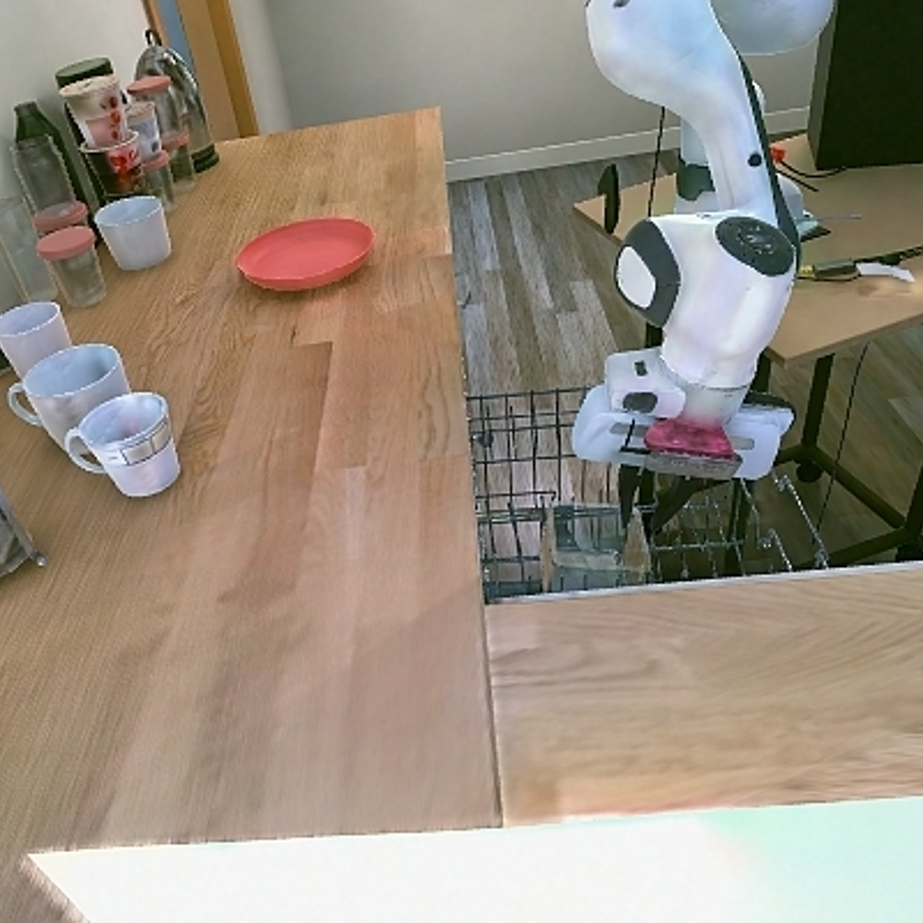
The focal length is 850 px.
Could you tell me the width of the white cup at x=134, y=464, in cm? Round it. Spell it out.
Answer: ten centimetres
Which one is closer up, the red plate or the white cup at x=134, y=464?
Answer: the white cup
